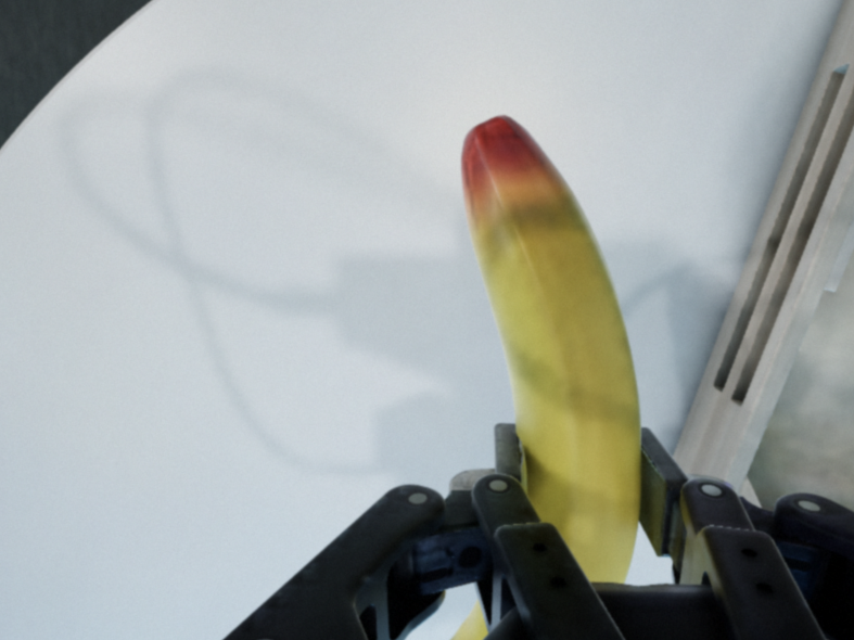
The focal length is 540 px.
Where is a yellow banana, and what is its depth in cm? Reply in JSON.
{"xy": [571, 372], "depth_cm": 13.2}
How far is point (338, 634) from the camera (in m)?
0.080
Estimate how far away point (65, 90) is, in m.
0.252
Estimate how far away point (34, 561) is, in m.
0.320
